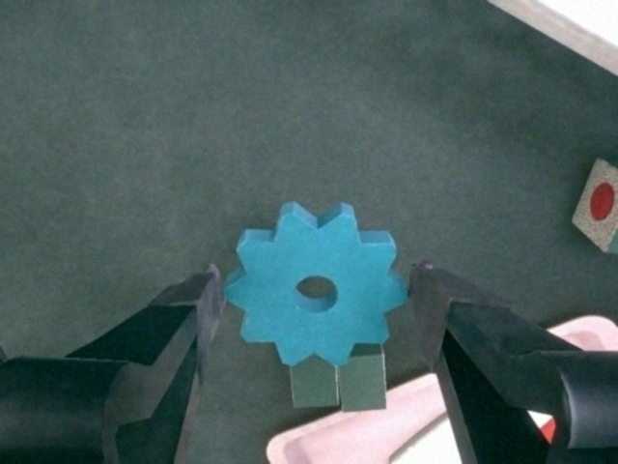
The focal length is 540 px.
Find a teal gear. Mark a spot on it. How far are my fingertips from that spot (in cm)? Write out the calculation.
Where the fingertips would meet: at (316, 283), depth ≈ 16.0 cm
Teal gear: at (289, 246), depth ≈ 15.1 cm
Forward = object depth - fingertip depth = 15.1 - 16.0 = -0.9 cm
Right of the fingertips ≈ -0.8 cm
Down from the fingertips ≈ -1.1 cm
Distance = √(forward² + right² + down²) = √((-0.9)² + (-0.8)² + (-1.1)²) = 1.6 cm
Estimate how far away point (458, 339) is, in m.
0.12
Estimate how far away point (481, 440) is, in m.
0.12
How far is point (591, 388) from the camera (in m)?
0.08
